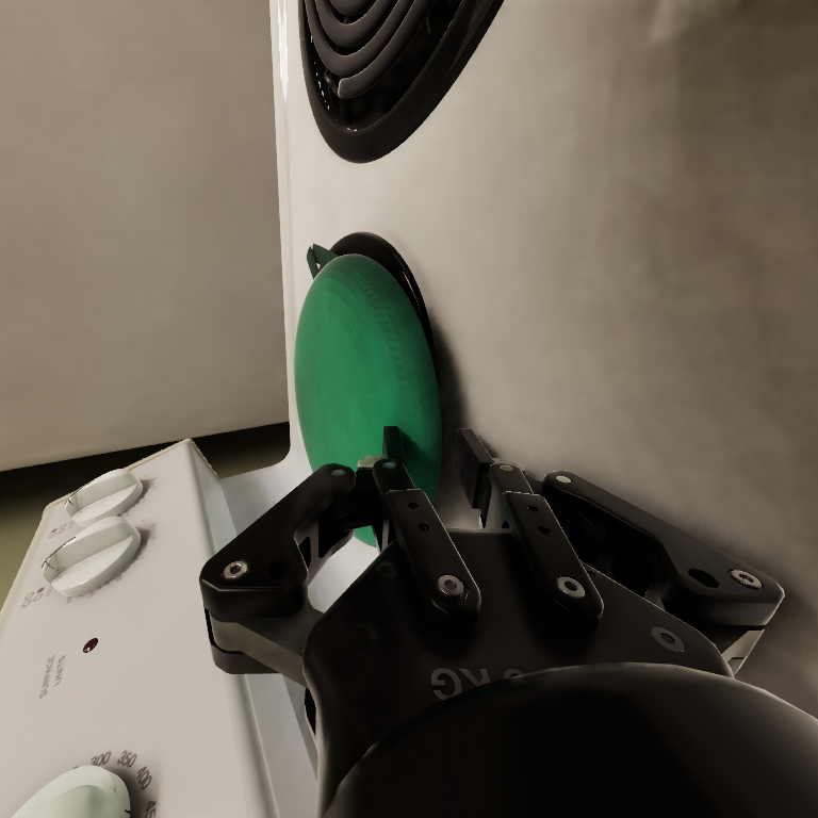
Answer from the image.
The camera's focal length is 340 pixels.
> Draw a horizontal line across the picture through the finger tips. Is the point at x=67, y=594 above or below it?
Below.
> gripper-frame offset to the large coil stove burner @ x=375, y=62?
Left by 2.5 cm, up by 18.0 cm, forward by 6.9 cm.
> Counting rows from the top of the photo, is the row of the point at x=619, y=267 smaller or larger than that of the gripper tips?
Smaller.
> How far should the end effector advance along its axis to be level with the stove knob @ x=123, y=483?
About 10.1 cm.
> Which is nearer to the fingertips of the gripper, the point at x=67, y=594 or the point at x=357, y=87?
The point at x=357, y=87.
